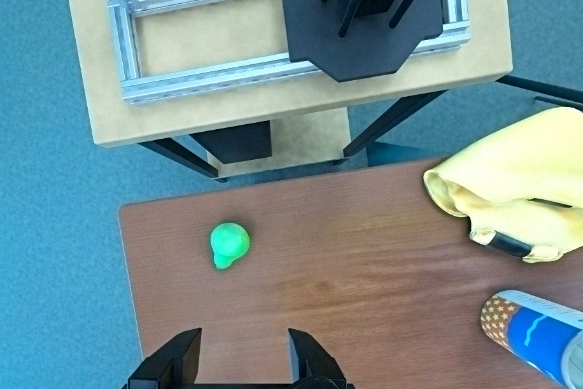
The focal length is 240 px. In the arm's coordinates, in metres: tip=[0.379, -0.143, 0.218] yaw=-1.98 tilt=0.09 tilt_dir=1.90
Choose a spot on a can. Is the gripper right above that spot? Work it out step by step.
Can: pixel (532, 322)
Where the gripper would land: (260, 279)
Offset right in the picture ≈ 0.246 m
Offset up in the picture ≈ -0.020 m
Picture right, in the arm's axes = (cos(yaw), sin(yaw)) = (cos(-1.98), sin(-1.98)) = (-0.398, -0.917)
Picture up, in the arm's axes = (-sin(yaw), cos(yaw)) = (0.917, -0.398)
Move = offset right · picture right + offset up · picture up = 0.246 · (-0.398, -0.917) + (-0.020) · (0.917, -0.398) = (-0.116, -0.218) m
Goal = tip + move = (0.379, -0.143) + (-0.116, -0.218) = (0.263, -0.361) m
Length of the move = √((-0.116)² + (-0.218)²) = 0.247 m
Lined up (within 0.02 m)? 0.247 ≥ 0.02, so no
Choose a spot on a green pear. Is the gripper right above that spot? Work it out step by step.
Green pear: pixel (229, 246)
Where the gripper would land: (260, 279)
Offset right in the picture ≈ -0.028 m
Offset up in the picture ≈ 0.045 m
Picture right, in the arm's axes = (cos(yaw), sin(yaw)) = (cos(-1.98), sin(-1.98)) = (-0.398, -0.917)
Picture up, in the arm's axes = (-sin(yaw), cos(yaw)) = (0.917, -0.398)
Move = offset right · picture right + offset up · picture up = -0.028 · (-0.398, -0.917) + 0.045 · (0.917, -0.398) = (0.052, 0.008) m
Goal = tip + move = (0.379, -0.143) + (0.052, 0.008) = (0.431, -0.135) m
Length of the move = √(0.052² + 0.008²) = 0.053 m
Lined up (within 0.02 m)? 0.053 ≥ 0.02, so no
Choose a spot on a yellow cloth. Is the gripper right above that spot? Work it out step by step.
Yellow cloth: pixel (498, 176)
Where the gripper would land: (260, 279)
Offset right in the picture ≈ 0.231 m
Offset up in the picture ≈ 0.112 m
Picture right, in the arm's axes = (cos(yaw), sin(yaw)) = (cos(-1.98), sin(-1.98)) = (-0.398, -0.917)
Picture up, in the arm's axes = (-sin(yaw), cos(yaw)) = (0.917, -0.398)
Move = offset right · picture right + offset up · picture up = 0.231 · (-0.398, -0.917) + 0.112 · (0.917, -0.398) = (0.011, -0.256) m
Goal = tip + move = (0.379, -0.143) + (0.011, -0.256) = (0.390, -0.399) m
Length of the move = √(0.011² + (-0.256)²) = 0.256 m
Lined up (within 0.02 m)? 0.256 ≥ 0.02, so no
